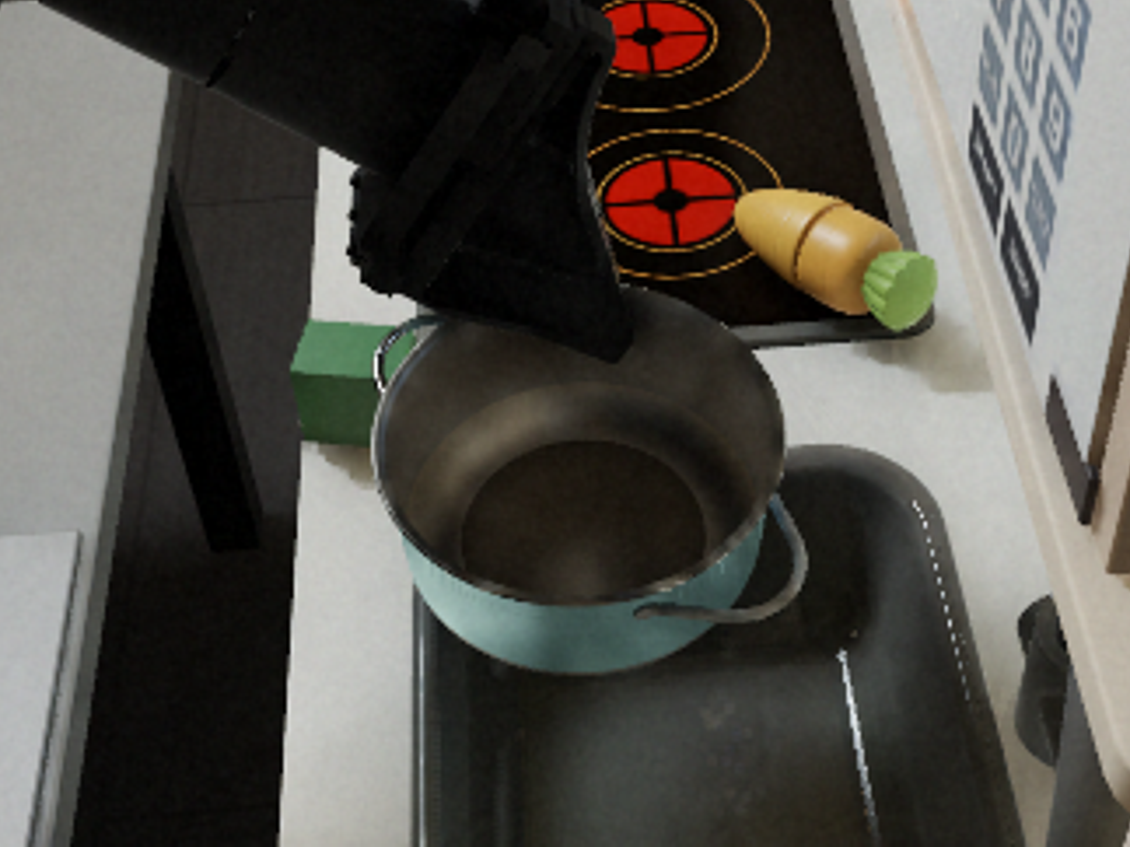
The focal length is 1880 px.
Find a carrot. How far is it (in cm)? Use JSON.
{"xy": [771, 225], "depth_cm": 70.1}
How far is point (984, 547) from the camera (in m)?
0.630
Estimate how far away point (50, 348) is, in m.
0.883
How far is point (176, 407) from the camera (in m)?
1.238
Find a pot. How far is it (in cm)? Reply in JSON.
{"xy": [558, 484], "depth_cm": 60.2}
